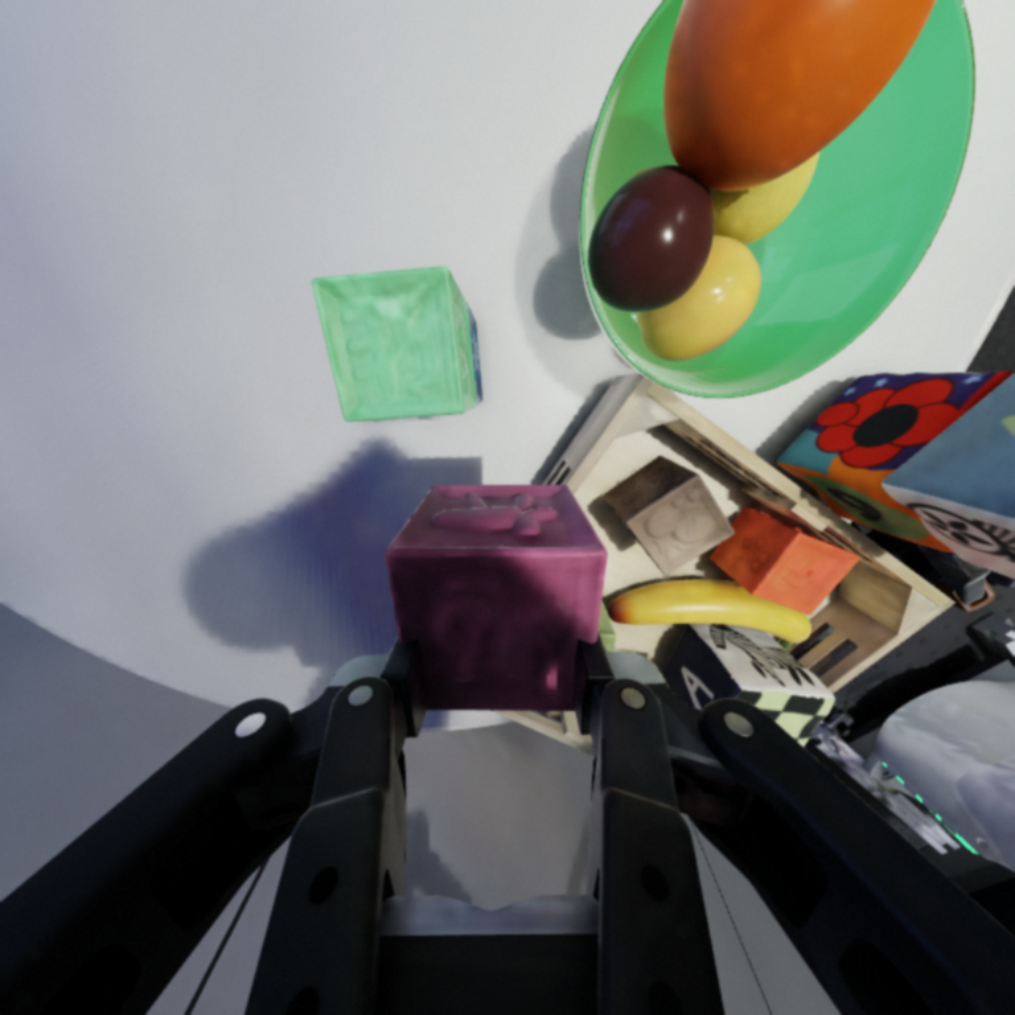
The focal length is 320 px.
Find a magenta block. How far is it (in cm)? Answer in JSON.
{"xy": [485, 648], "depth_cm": 8.7}
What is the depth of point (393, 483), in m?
0.262
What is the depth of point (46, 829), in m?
0.396
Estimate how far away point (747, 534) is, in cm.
25.6
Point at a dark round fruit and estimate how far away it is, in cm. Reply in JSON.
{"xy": [673, 245], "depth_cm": 13.0}
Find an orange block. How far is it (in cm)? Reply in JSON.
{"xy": [801, 563], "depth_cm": 22.6}
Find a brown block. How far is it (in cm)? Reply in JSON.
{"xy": [676, 526], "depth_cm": 21.6}
